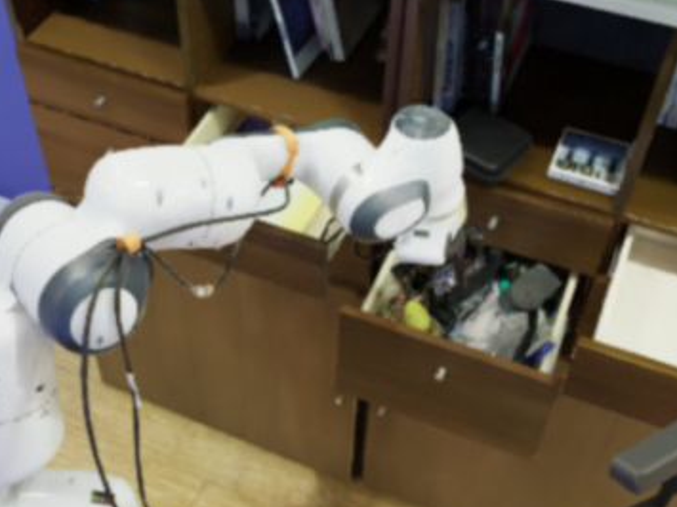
camera distance: point 218,395 less than point 151,16?
Answer: Nope.
Between point 353,223 and point 277,2, which is at greater depth?
Answer: Looking at point 353,223 and point 277,2, the one further back is point 277,2.
Depth to the open drawer @ 388,376, please. Give it in m.
Answer: The open drawer @ 388,376 has a depth from the camera of 1.59 meters.
